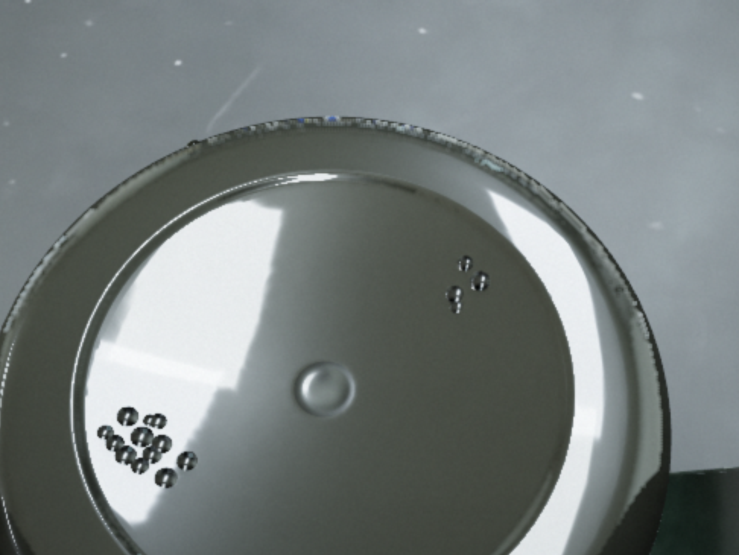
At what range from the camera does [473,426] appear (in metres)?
0.089

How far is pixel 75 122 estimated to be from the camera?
0.251m

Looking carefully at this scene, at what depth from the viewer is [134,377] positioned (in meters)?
0.091

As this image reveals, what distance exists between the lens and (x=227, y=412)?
0.090m

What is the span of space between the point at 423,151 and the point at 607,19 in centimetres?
18.5

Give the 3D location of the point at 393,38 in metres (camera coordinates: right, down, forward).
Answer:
(0.006, -0.064, 0.264)

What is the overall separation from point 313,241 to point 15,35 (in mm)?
200

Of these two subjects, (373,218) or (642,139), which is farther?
(642,139)

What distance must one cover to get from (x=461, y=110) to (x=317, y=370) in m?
0.169

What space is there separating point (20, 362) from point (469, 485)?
4.1 centimetres

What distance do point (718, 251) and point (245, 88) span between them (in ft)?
0.405

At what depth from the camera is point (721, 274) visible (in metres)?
0.227

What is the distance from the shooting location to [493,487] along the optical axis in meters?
0.085

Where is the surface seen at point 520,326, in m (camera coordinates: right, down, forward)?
(0.014, 0.005, 0.092)

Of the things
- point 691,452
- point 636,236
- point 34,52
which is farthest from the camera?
point 34,52

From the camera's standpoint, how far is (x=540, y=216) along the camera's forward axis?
0.097m

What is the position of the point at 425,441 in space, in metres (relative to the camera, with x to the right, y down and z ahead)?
(0.005, 0.015, 0.089)

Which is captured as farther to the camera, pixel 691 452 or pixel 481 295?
pixel 691 452

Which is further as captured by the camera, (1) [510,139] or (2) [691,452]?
(1) [510,139]

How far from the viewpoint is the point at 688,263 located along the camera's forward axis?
0.229m

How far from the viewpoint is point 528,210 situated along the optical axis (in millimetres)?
97

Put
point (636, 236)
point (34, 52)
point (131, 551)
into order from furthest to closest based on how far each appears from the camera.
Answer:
point (34, 52)
point (636, 236)
point (131, 551)

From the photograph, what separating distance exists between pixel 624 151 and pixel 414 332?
0.166m
